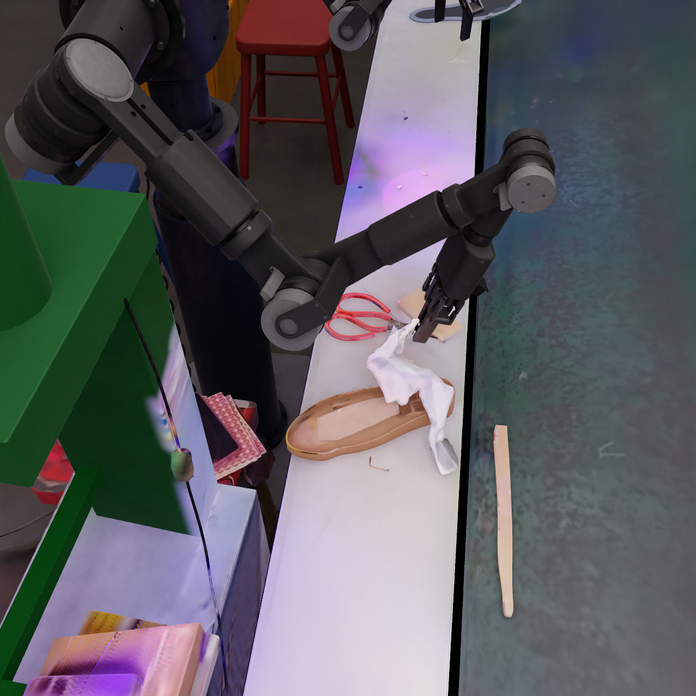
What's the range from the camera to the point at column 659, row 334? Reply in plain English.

Looking through the camera, the point at column 659, row 334 is about 147cm away.

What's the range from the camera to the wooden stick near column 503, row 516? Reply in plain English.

Looking through the camera, the wooden stick near column 503, row 516 is about 124cm away.

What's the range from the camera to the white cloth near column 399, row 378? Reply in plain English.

Looking through the camera, the white cloth near column 399, row 378 is about 127cm away.

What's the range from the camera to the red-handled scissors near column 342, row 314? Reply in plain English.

Looking through the camera, the red-handled scissors near column 342, row 314 is about 144cm away.

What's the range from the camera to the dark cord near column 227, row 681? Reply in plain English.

Looking through the camera, the dark cord near column 227, row 681 is about 123cm away.

